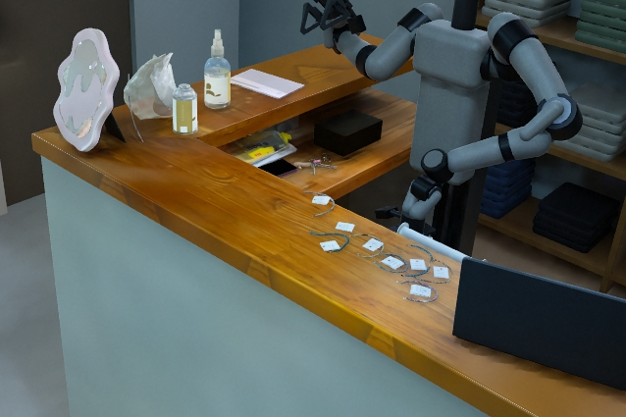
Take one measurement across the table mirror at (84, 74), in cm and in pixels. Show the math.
Actual size ≈ 30.1 cm
Edge pixels: (81, 30), (91, 150)
Size in pixels = √((91 − 81)² + (150 − 30)²) = 120 px
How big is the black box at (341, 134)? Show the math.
Actual size ≈ 22.9 cm
Edge pixels: (317, 145), (380, 119)
Size in pixels = √((380 − 317)² + (145 − 119)²) = 68 px
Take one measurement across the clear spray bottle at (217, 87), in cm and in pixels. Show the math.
Actual size ≈ 13.9 cm
Edge pixels: (217, 59), (217, 108)
Size in pixels = 108 − 59 = 49 px
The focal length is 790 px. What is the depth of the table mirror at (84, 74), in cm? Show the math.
Depth = focal length × actual size / size in pixels = 790 × 30.1 / 120 = 198.2 cm
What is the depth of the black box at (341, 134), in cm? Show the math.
Depth = focal length × actual size / size in pixels = 790 × 22.9 / 68 = 266.0 cm
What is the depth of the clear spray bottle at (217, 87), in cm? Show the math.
Depth = focal length × actual size / size in pixels = 790 × 13.9 / 49 = 224.1 cm
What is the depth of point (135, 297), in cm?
195.6
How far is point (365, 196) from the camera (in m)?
3.19
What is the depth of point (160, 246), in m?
1.81
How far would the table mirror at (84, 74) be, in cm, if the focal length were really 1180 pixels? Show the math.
Depth = focal length × actual size / size in pixels = 1180 × 30.1 / 120 = 296.0 cm
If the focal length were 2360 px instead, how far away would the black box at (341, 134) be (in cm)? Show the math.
Depth = focal length × actual size / size in pixels = 2360 × 22.9 / 68 = 794.8 cm
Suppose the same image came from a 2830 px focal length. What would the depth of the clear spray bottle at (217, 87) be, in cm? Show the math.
Depth = focal length × actual size / size in pixels = 2830 × 13.9 / 49 = 802.8 cm
